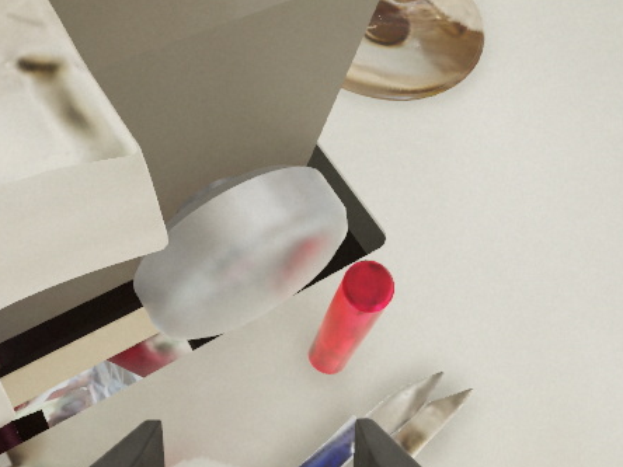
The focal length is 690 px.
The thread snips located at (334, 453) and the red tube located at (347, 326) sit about 5 cm from each other.
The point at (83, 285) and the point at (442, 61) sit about 18 cm from each other.
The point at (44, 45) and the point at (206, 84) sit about 6 cm from each other.
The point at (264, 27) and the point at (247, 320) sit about 8 cm from each other.
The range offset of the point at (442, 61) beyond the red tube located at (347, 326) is 11 cm.
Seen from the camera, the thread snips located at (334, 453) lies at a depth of 21 cm.
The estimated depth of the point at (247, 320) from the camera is 20 cm.
